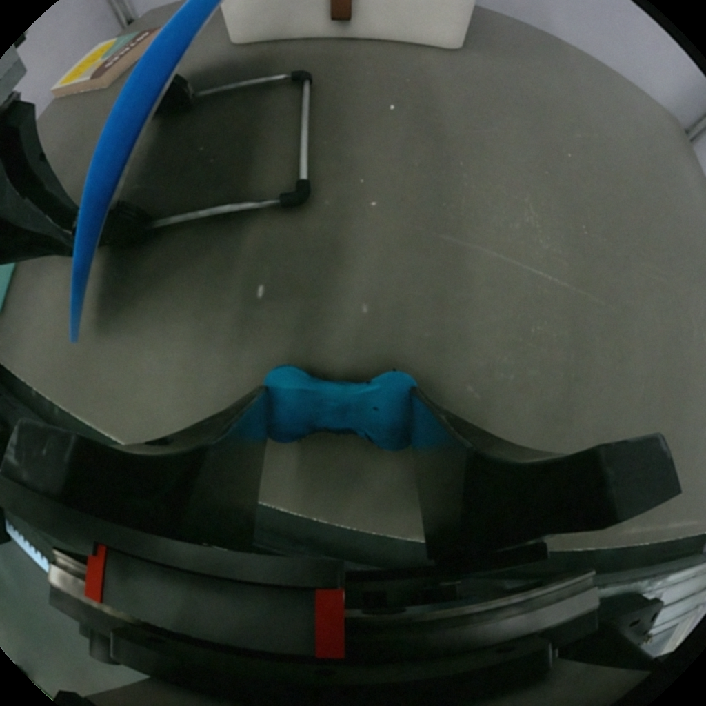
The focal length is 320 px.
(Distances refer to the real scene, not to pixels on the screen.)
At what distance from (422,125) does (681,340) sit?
0.300 meters

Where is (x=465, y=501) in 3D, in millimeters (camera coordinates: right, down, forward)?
(32, 42, 79)

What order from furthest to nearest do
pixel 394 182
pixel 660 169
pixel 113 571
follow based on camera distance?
pixel 660 169, pixel 394 182, pixel 113 571

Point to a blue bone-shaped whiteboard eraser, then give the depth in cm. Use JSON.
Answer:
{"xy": [386, 414], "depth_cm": 14.2}

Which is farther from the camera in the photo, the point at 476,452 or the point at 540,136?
the point at 540,136

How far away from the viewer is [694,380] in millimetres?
174

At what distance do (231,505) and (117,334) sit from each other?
15.9 centimetres

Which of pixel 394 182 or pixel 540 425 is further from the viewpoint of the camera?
pixel 394 182

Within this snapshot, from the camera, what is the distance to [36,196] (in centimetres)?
11.5

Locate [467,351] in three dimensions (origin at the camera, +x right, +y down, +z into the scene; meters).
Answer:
(0.066, -0.001, 0.174)

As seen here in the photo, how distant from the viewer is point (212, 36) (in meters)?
0.230

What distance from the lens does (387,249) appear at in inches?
7.20

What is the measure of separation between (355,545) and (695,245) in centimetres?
47.0

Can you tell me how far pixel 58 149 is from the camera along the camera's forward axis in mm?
205

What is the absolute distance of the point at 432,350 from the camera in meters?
0.174

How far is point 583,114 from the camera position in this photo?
21.5 centimetres

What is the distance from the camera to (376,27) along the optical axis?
20.7 cm

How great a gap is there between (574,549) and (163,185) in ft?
1.335
